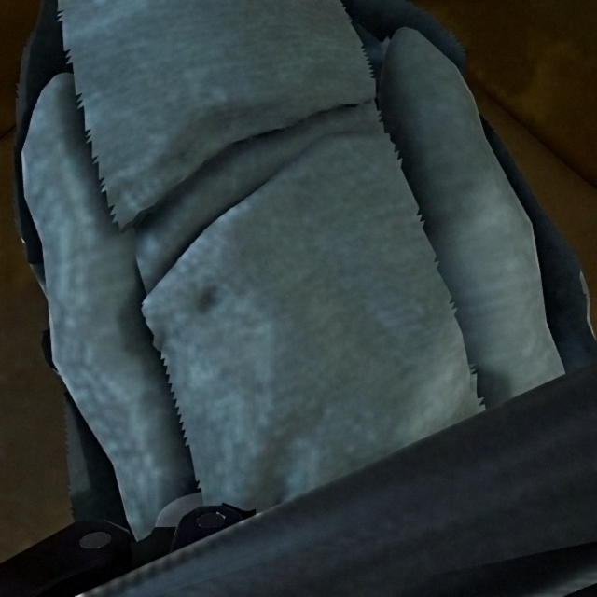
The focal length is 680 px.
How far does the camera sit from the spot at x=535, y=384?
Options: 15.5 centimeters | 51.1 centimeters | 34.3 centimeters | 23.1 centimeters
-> 15.5 centimeters
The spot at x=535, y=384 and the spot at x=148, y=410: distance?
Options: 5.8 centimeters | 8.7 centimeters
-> 8.7 centimeters
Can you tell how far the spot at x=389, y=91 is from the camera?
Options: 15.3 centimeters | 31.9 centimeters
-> 15.3 centimeters
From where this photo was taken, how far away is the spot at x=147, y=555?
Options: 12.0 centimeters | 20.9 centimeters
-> 12.0 centimeters
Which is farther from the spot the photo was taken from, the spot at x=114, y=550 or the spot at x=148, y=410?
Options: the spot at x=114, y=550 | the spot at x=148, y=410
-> the spot at x=148, y=410
